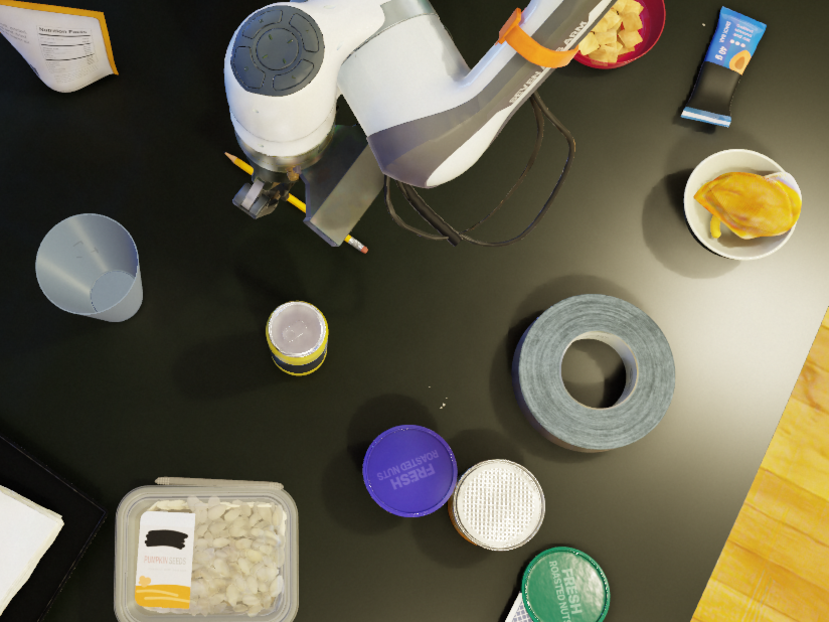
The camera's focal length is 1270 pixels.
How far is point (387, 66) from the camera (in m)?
0.958
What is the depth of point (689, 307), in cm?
131.7
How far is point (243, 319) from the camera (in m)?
1.314
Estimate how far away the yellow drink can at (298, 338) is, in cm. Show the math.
Actual size ~ 5.6 cm
Edge pixels: (266, 338), (327, 338)
Apparent size = 327 - 266 = 61 px
Distance = focal length * actual size / apparent size = 1270 * 5.6 / 61 = 116.6 cm
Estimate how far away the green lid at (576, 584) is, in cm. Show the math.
Actual size ~ 8.7 cm
Edge pixels: (521, 584), (608, 584)
Apparent size = 608 - 521 = 87 px
Distance = focal length * actual size / apparent size = 1270 * 8.7 / 87 = 127.0 cm
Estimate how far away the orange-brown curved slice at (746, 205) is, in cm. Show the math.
Actual size ~ 9.6 cm
Edge pixels: (702, 205), (800, 205)
Apparent size = 800 - 702 = 98 px
Distance = focal length * actual size / apparent size = 1270 * 9.6 / 98 = 124.4 cm
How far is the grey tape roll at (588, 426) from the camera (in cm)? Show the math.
Actual size ~ 16.0 cm
Edge pixels: (537, 431), (650, 317)
Apparent size = sqrt((650 - 537)**2 + (431 - 317)**2) = 161 px
Distance = focal length * actual size / apparent size = 1270 * 16.0 / 161 = 126.2 cm
